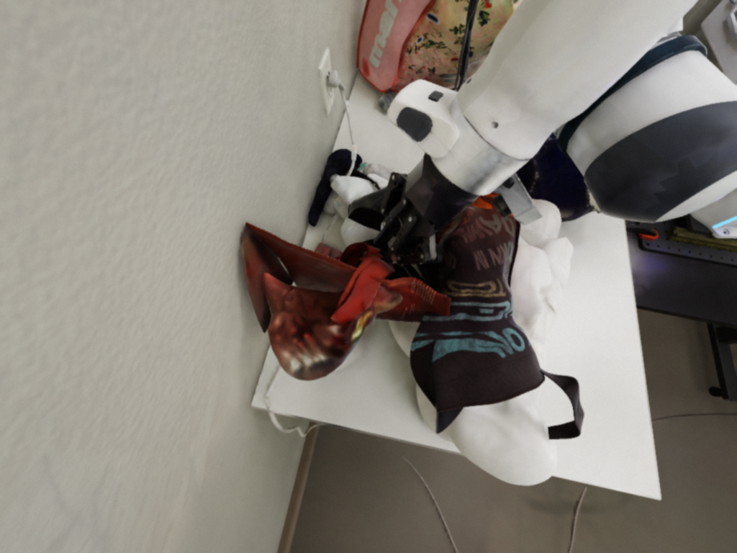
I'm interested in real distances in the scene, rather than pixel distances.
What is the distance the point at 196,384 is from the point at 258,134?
35.6 centimetres

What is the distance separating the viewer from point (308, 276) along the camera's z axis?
469 mm

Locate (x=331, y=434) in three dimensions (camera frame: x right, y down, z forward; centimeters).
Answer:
(-17.5, 74.5, 136.2)

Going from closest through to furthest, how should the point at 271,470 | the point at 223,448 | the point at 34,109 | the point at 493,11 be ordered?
the point at 34,109 → the point at 223,448 → the point at 493,11 → the point at 271,470

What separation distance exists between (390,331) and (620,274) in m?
0.542

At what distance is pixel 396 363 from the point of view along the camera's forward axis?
1.929 feet

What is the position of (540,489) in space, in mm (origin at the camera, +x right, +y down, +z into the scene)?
(764, 947, 1285)

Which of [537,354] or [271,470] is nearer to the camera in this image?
[537,354]

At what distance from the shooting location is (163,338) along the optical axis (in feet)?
1.007

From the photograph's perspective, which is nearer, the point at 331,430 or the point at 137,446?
the point at 137,446

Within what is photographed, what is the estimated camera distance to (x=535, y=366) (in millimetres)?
324

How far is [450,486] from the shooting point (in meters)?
1.289

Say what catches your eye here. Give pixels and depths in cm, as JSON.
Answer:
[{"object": "wall socket", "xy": [326, 60], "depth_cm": 60.9}, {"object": "red cloth", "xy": [322, 331], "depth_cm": 38.5}]

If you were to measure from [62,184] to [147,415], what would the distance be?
239 millimetres

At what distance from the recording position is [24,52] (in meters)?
0.161

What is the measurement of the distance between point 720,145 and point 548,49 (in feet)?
0.407

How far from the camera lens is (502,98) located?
0.210 metres

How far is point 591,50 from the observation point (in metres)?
0.172
